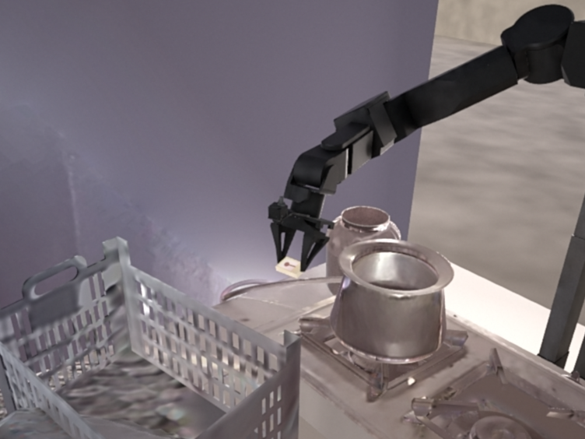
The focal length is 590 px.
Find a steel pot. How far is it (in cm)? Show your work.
Pixel: (396, 301)
Edges: (336, 294), (445, 308)
Size in the image = √((445 - 336)² + (308 - 294)²) = 110 px
Real size ≈ 15.6 cm
Distance = focal length · real size / size in the image = 590 · 15.6 / 110 = 83.7 cm
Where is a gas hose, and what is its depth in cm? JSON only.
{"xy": [233, 293], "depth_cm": 125.2}
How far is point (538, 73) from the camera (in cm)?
120.0
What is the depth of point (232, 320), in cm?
85.5
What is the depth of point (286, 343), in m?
0.80
